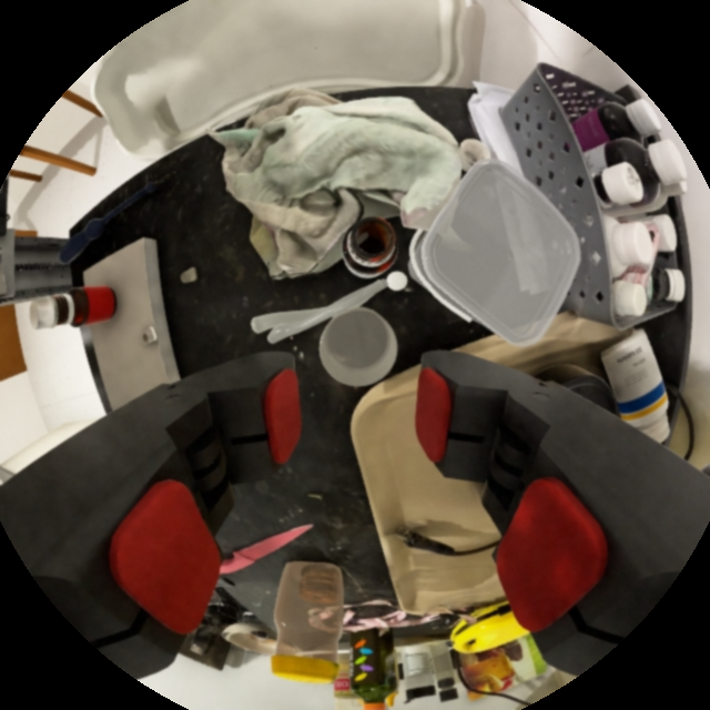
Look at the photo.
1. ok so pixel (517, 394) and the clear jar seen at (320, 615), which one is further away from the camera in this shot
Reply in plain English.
Of pixel (517, 394) and the clear jar seen at (320, 615), the camera is farther from the clear jar seen at (320, 615).
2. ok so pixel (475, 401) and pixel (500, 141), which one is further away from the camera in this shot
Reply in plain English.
Of pixel (475, 401) and pixel (500, 141), the camera is farther from pixel (500, 141).
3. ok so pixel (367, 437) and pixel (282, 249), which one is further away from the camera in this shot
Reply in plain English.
Of pixel (367, 437) and pixel (282, 249), the camera is farther from pixel (367, 437).
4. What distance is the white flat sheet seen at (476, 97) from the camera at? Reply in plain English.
In this image, the depth of the white flat sheet seen at (476, 97) is roughly 5.5 in.
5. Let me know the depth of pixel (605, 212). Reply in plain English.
The distance between the camera and pixel (605, 212) comes out to 4.9 in.
